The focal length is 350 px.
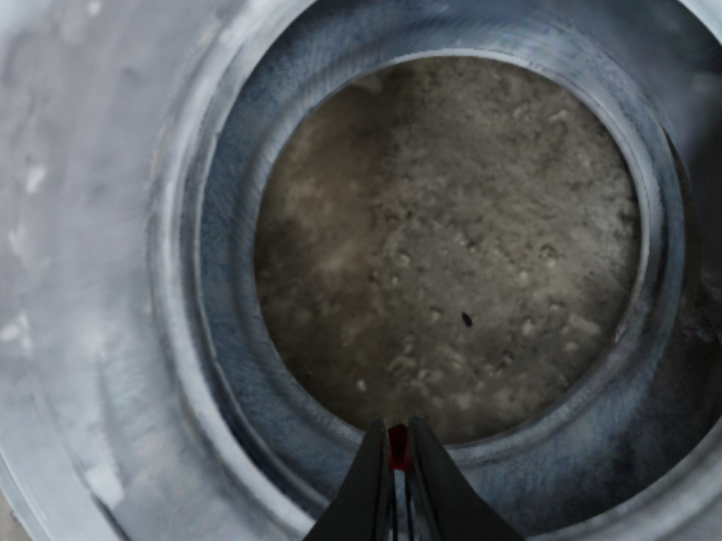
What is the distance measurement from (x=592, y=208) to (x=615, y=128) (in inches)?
2.71

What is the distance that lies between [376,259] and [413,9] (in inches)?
8.26

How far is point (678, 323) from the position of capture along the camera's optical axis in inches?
11.80

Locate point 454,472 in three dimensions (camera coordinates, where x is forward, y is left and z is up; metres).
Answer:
(0.065, -0.018, -0.039)

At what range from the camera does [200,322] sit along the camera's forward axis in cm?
18.5

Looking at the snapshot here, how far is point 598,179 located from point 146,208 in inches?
13.73

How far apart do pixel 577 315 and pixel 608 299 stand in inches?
1.30

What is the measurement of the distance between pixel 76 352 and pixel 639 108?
1.409 ft

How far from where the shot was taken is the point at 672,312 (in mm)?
296

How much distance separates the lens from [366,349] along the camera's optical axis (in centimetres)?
32.7

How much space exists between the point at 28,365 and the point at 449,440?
30.3cm

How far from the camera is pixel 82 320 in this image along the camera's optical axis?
0.158 metres

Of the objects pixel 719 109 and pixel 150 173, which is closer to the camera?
pixel 150 173

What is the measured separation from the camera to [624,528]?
0.177 meters

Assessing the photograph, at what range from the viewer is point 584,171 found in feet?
1.007

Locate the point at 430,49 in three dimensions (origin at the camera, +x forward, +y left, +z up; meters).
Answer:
(0.270, -0.055, 0.171)

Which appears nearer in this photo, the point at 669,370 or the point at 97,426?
the point at 97,426

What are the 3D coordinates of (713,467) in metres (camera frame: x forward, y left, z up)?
(0.176, -0.195, -0.109)

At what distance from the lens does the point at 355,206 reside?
0.326m

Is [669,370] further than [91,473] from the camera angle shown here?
Yes

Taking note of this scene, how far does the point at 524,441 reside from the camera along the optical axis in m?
0.277
